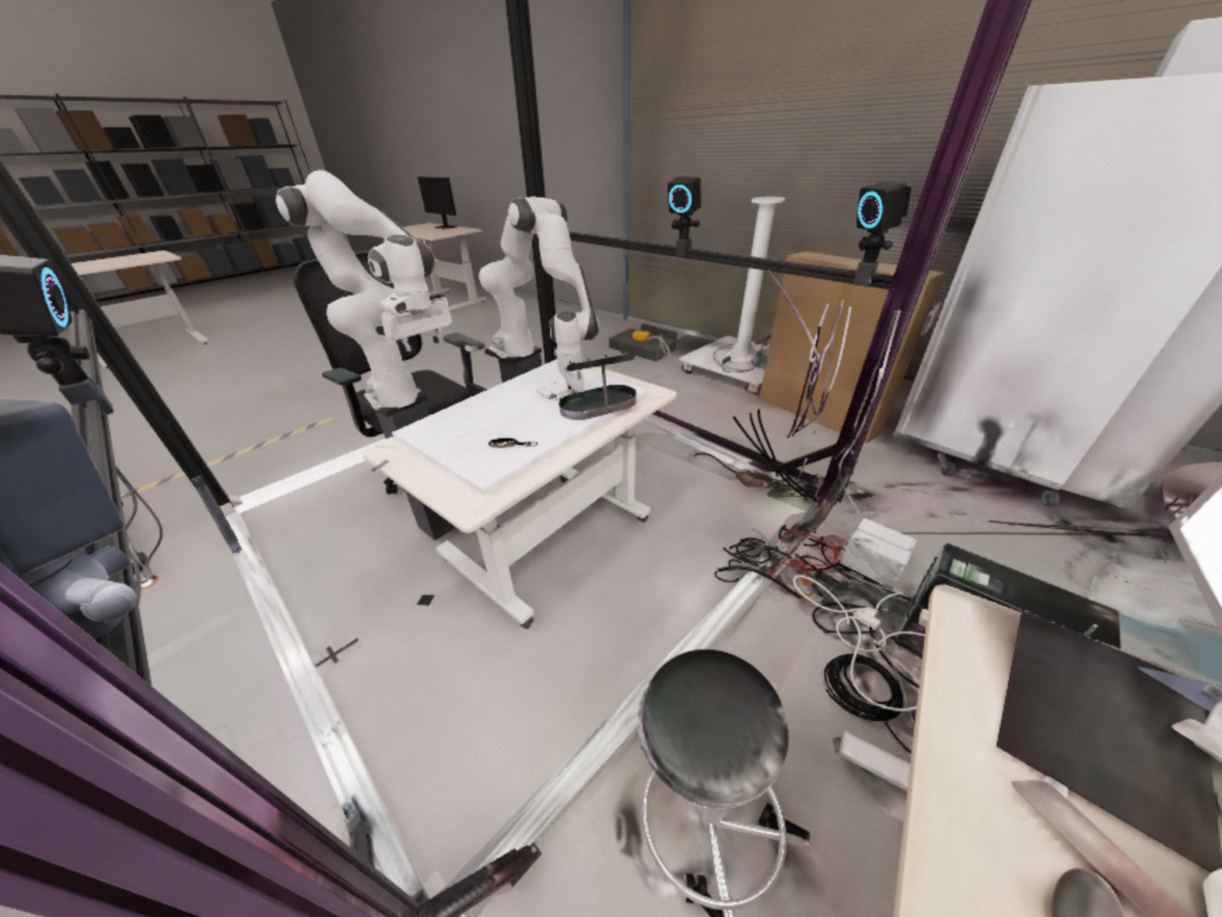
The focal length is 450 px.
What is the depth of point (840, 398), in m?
2.541
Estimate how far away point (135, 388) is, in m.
1.775
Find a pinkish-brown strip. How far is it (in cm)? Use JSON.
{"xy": [1067, 819], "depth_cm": 60.2}
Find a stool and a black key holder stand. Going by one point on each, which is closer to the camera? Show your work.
Stool: at (722, 725), depth ≈ 90.8 cm
Black key holder stand: at (597, 398), depth ≈ 168.9 cm
Compare the depths: 90.8 < 168.9
Closer: stool
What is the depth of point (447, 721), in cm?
137.9
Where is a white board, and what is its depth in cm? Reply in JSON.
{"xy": [455, 430], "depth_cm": 153.9}
